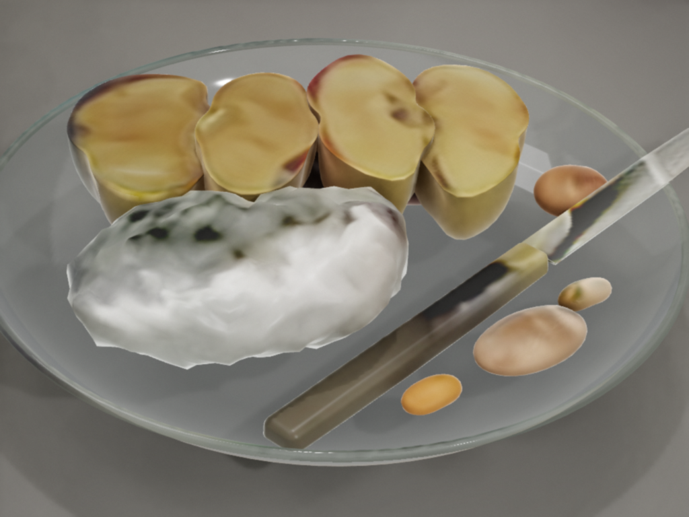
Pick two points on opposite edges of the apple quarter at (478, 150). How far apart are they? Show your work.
Real size ≈ 2.9 cm
Endpoints: (426, 152), (522, 150)
Apparent size = √((522 - 426)² + (152 - 150)²) = 96 px
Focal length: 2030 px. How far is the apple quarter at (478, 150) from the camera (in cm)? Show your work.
Depth = focal length · real size / apparent size = 2030 · 2.9 / 96 = 61.3 cm
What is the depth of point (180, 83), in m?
0.657
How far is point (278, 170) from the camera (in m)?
0.604
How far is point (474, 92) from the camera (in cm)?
64.7
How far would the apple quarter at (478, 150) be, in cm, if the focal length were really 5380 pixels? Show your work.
Depth = focal length · real size / apparent size = 5380 · 2.9 / 96 = 162.5 cm
